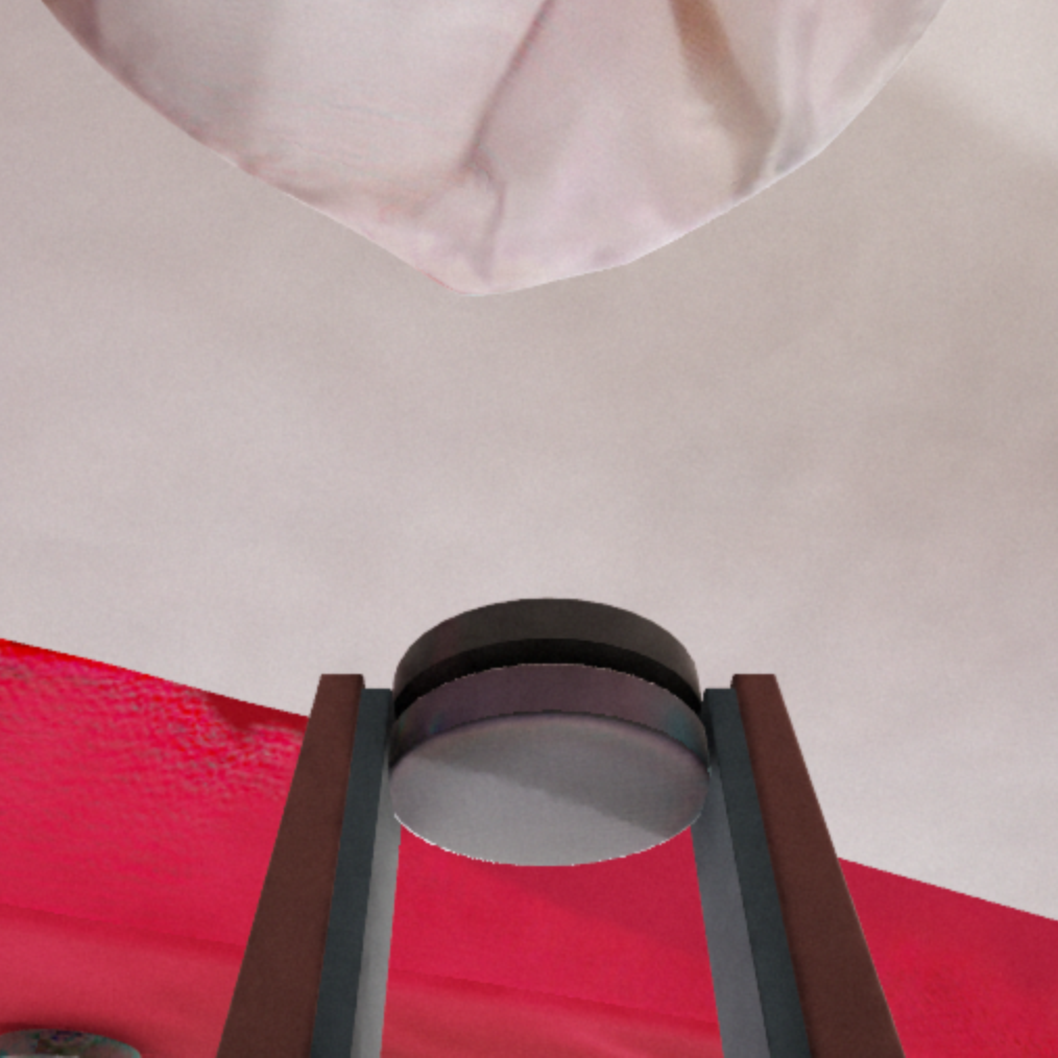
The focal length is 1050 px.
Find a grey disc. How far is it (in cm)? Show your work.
Position in the image: (572, 706)
Endpoints: (390, 731), (704, 731)
Apparent size = 704 - 390 = 314 px
Physical size ≈ 3.0 cm
Depth = focal length · physical size / apparent size = 1050 · 3.0 / 314 = 10.0 cm
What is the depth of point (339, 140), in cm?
39.2
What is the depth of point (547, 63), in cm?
42.8
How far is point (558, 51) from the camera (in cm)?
42.9
